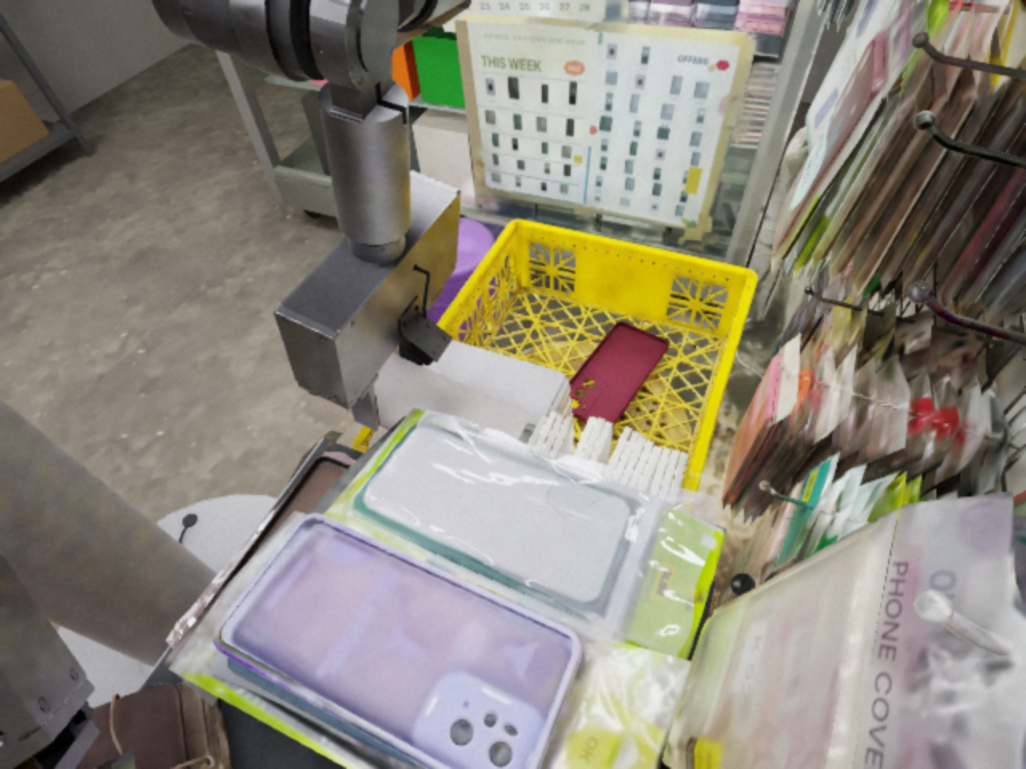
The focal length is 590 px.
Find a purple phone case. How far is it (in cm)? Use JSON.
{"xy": [395, 641], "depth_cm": 29.6}
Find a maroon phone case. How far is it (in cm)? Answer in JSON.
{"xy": [621, 356], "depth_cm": 76.5}
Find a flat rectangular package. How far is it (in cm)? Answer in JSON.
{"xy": [590, 540], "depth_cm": 33.9}
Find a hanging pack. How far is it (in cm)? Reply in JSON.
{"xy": [892, 52], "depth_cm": 40.1}
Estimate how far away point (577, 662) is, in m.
0.28
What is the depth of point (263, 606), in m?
0.31
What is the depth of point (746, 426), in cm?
64.1
